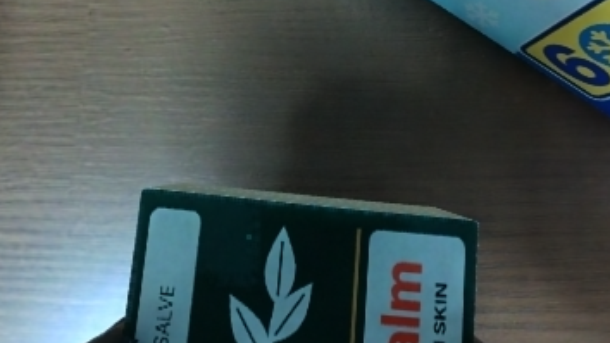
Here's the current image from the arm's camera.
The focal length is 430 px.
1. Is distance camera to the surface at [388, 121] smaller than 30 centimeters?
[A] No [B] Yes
[B]
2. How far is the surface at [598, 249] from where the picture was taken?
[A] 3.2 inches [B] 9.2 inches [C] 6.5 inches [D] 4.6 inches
[C]
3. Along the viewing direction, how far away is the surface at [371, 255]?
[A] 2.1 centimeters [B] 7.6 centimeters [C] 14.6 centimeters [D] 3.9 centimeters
[B]
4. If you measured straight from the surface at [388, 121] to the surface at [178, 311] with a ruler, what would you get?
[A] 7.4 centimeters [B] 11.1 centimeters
[B]
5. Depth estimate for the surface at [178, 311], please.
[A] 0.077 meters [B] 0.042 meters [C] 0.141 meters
[A]
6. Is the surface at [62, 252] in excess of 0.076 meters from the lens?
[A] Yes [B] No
[A]
